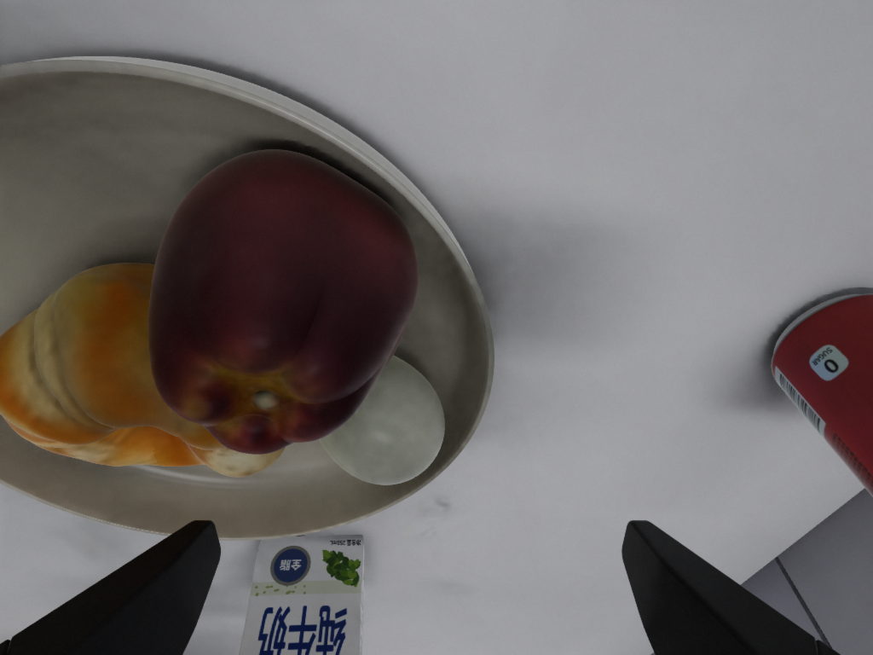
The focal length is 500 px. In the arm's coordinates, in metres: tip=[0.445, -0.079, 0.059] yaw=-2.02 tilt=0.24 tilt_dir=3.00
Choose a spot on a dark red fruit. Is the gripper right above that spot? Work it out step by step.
Dark red fruit: at (229, 311)
Spot straight below the gripper: (407, 267)
Offset right in the picture ≈ -0.036 m
Offset up in the picture ≈ 0.040 m, after correcting for the viewing angle (in raw pixels, the point is below the landing spot)
Picture right, in the arm's axes = (cos(yaw), sin(yaw)) = (cos(-2.02), sin(-2.02)) = (-0.434, -0.901)
Picture up, in the arm's axes = (-sin(yaw), cos(yaw)) = (0.901, -0.434)
Move = offset right · picture right + offset up · picture up = -0.036 · (-0.434, -0.901) + 0.040 · (0.901, -0.434) = (0.052, 0.015) m
New position = tip + move = (0.445, -0.079) + (0.052, 0.015) = (0.497, -0.064) m
Length of the move = √(0.052² + 0.015²) = 0.054 m
Lined up (within 0.02 m)? 0.054 ≥ 0.02, so no
